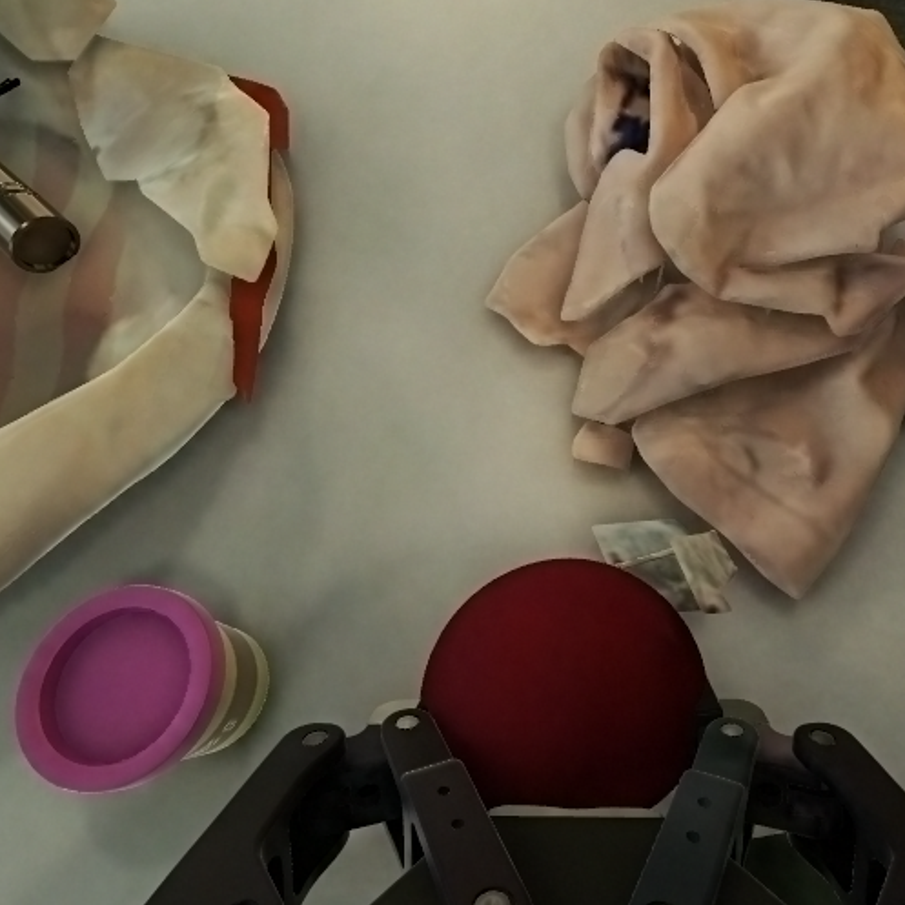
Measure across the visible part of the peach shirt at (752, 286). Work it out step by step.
Real span ≈ 17.4 cm
Opposite edges: (643, 457), (904, 51)
Span in the image = sqrt((904 - 643)^2 + (457 - 51)^2) = 483 px
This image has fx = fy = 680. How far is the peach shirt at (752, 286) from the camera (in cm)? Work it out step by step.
Distance = focal length * real span / span in the image = 680 * 17.4 / 483 = 24.5 cm
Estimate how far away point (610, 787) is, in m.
0.150
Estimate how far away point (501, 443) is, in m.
0.260
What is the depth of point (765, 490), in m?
0.238
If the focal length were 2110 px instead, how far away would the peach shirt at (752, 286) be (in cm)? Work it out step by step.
Distance = focal length * real span / span in the image = 2110 * 17.4 / 483 = 76.0 cm
